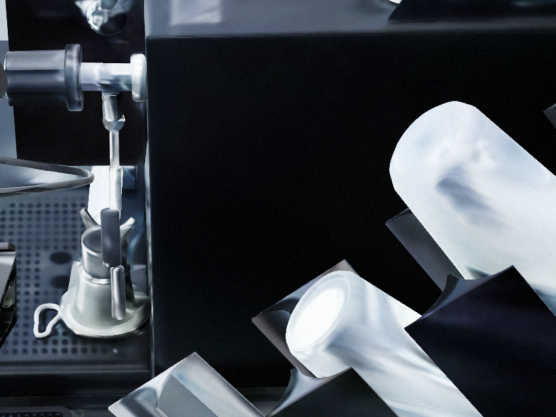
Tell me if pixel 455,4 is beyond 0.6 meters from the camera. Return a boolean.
true
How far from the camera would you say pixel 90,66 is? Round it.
1.3 meters
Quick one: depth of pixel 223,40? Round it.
1.3 meters
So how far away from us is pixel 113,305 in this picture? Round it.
1.4 meters
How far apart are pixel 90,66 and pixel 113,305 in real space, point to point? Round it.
0.2 meters
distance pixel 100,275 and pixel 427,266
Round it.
0.4 meters
